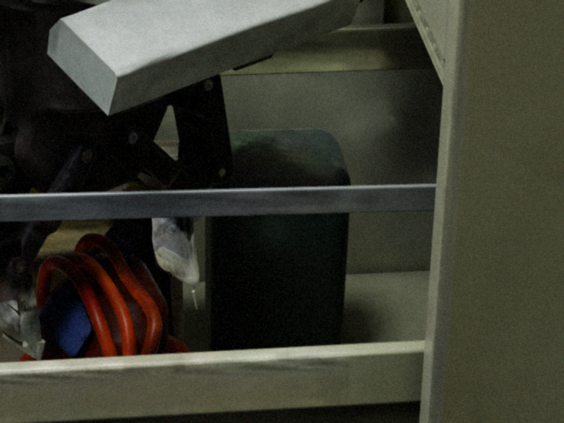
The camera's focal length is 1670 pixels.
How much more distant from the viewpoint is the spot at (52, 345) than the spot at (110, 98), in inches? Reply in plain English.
The spot at (52, 345) is farther from the camera than the spot at (110, 98) by 6.2 in.

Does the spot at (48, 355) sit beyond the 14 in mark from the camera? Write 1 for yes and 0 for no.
1

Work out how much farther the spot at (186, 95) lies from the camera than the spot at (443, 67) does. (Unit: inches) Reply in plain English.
Subtracting the depth of the spot at (443, 67) from that of the spot at (186, 95) gives 5.8 in.

